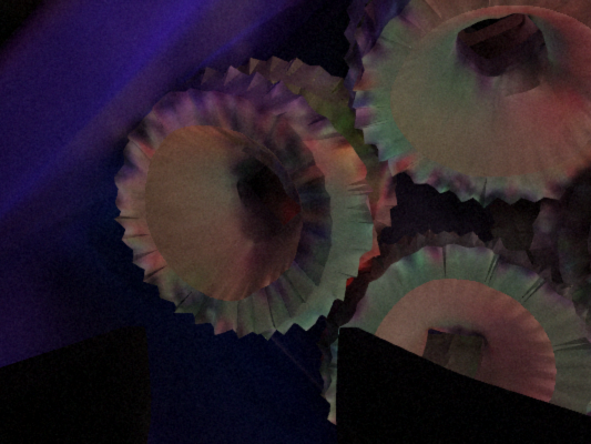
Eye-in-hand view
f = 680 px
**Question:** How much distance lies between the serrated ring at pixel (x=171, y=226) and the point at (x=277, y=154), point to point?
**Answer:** 1.6 inches.

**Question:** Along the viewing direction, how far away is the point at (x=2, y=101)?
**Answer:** 4.9 inches.

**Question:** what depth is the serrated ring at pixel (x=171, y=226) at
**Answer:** 6.8 inches.

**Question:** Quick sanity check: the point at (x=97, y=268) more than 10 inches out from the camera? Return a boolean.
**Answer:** False

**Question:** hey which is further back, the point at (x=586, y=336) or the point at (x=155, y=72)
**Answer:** The point at (x=586, y=336).

